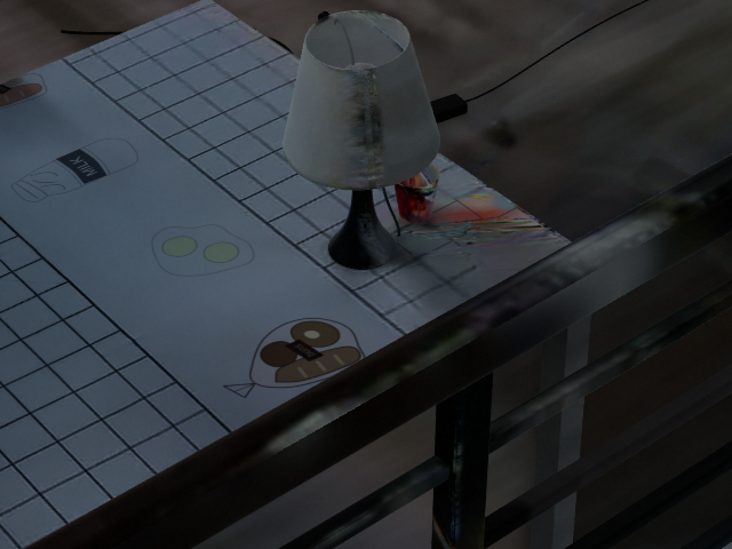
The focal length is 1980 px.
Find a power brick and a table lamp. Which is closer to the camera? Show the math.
Power brick: at (455, 103), depth ≈ 454.8 cm
Table lamp: at (368, 134), depth ≈ 264.9 cm
Compare the depths: 264.9 < 454.8
Answer: table lamp
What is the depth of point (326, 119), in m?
2.652
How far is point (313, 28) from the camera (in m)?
2.699
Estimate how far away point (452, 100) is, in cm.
455.9
